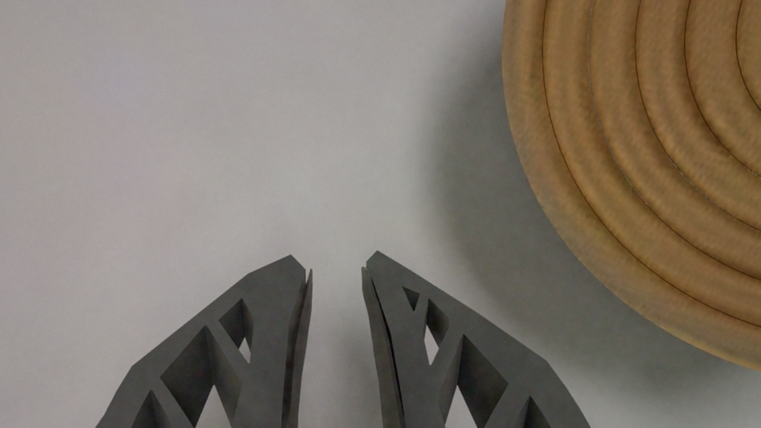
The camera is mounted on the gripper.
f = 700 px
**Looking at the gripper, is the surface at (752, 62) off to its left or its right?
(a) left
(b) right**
(b)

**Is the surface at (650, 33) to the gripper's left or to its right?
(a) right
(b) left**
(a)

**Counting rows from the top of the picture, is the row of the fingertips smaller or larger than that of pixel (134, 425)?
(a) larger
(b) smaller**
(b)

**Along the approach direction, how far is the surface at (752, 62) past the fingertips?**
9 mm.

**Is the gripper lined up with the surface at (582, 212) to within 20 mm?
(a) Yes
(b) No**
(b)

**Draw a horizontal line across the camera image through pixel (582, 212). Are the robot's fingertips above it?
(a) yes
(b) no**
(b)

